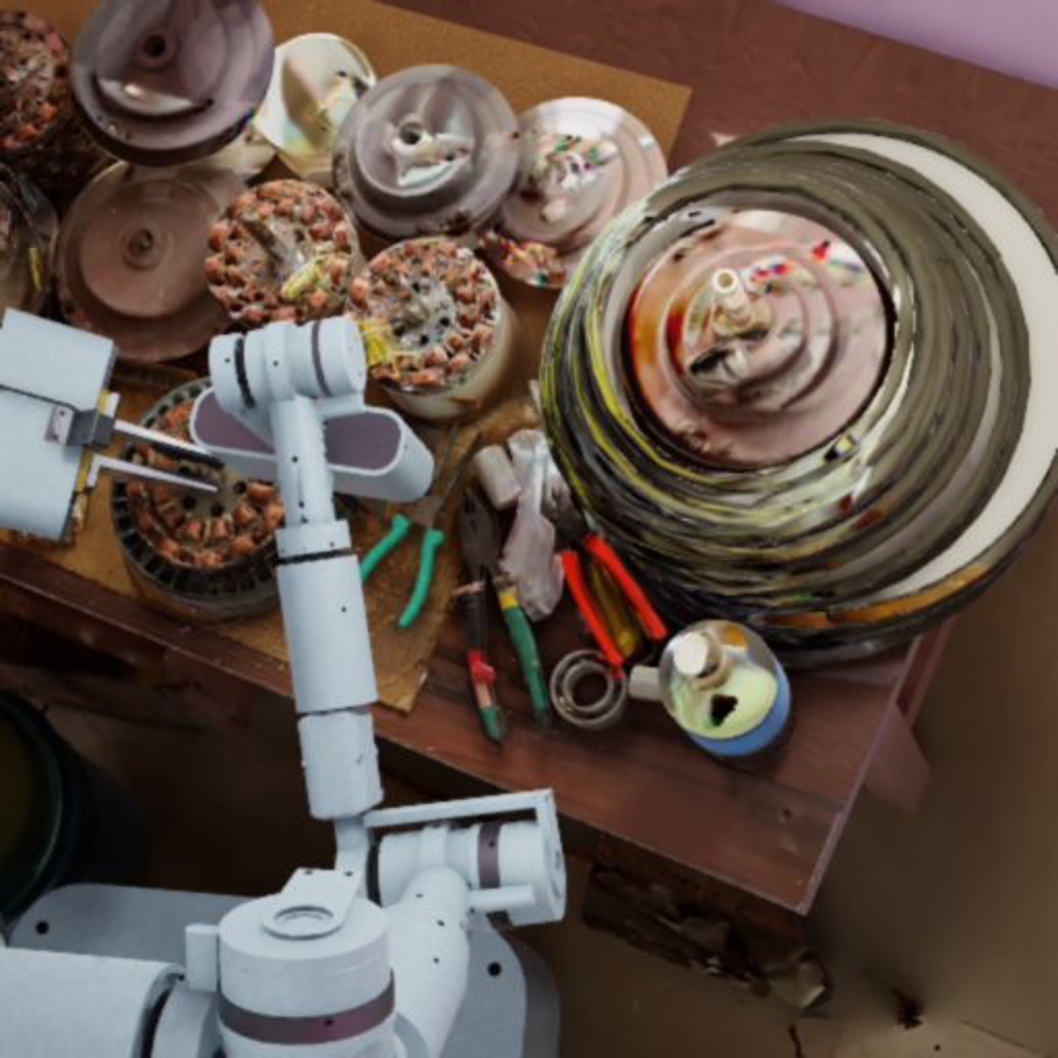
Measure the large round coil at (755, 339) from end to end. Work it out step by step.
True size ≈ 18.5 cm
Edges: (618, 339), (886, 339)
Size in the image = 886 - 618 = 268 px
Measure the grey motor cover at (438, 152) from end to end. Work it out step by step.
True size ≈ 14.7 cm
Edges: (333, 160), (520, 146)
Size in the image = sqrt((520 - 333)^2 + (160 - 146)^2) = 188 px
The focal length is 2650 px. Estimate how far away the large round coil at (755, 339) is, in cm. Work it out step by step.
Depth = focal length * true size / size in the image = 2650 * 18.5 / 268 = 182.9 cm
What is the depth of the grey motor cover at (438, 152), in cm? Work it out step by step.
Depth = focal length * true size / size in the image = 2650 * 14.7 / 188 = 207.2 cm
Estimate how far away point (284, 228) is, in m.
2.047
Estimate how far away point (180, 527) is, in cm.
203.4
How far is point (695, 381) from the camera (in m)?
1.768
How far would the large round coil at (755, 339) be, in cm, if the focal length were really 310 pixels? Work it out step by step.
Depth = focal length * true size / size in the image = 310 * 18.5 / 268 = 21.4 cm
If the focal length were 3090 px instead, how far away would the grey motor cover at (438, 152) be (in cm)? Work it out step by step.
Depth = focal length * true size / size in the image = 3090 * 14.7 / 188 = 241.6 cm
